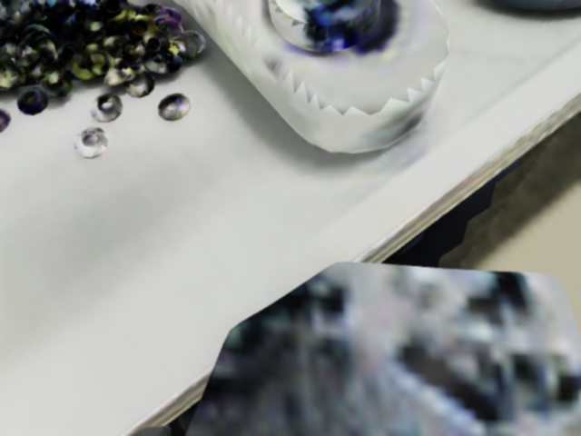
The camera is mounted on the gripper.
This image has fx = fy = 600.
the spot at pixel [468, 403] or the small ring at [106, 103] in front: the spot at pixel [468, 403]
spatial distance the spot at pixel [547, 173] to the small ring at [106, 103]: 307 millimetres
distance from camera to the spot at pixel [360, 152]: 169 millimetres
the spot at pixel [354, 383] distance from viewpoint: 108 millimetres
